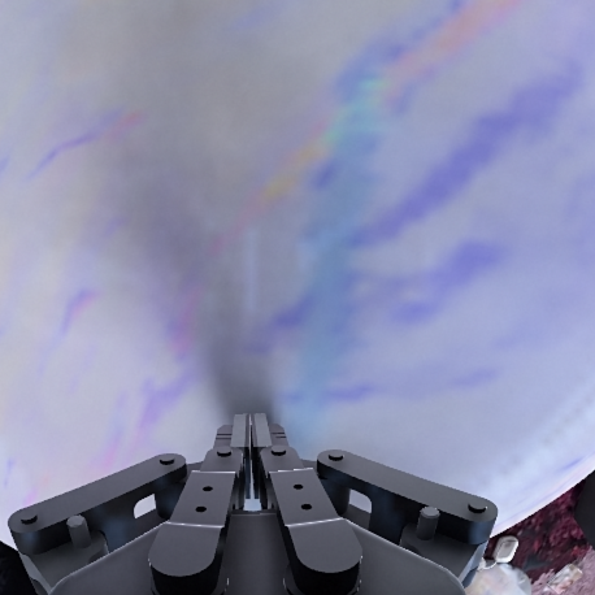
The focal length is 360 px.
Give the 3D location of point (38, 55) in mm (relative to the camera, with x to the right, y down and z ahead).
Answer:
(-178, -190, 173)

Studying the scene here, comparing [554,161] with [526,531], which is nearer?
[554,161]

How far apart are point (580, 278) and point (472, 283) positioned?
0.048 metres

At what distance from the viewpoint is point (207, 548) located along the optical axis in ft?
0.165

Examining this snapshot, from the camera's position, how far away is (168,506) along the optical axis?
0.299ft

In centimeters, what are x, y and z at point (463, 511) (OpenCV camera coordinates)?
(4.3, 5.0, 7.1)

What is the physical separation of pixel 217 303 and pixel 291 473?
8.9 centimetres

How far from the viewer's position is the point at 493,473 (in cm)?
12.4

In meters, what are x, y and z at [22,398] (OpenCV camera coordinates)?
(-0.185, 0.064, 0.183)

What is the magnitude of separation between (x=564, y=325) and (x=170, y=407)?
181mm

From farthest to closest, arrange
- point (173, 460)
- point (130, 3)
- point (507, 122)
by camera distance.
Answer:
point (130, 3) → point (507, 122) → point (173, 460)

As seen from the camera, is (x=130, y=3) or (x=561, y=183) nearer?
(x=561, y=183)

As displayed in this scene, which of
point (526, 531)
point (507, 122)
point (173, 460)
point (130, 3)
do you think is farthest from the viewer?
point (526, 531)

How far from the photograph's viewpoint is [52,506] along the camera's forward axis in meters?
0.063

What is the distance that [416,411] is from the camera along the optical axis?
134 millimetres

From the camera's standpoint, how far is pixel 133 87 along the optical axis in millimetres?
160

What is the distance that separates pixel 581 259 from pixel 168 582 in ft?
0.537

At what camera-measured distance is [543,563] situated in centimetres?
56.5

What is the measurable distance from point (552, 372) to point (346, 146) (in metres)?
0.122

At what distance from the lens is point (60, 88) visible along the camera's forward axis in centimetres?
17.0

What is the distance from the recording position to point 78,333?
172 mm

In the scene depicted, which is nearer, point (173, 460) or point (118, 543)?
point (118, 543)

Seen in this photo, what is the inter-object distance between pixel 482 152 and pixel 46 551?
18.9 cm
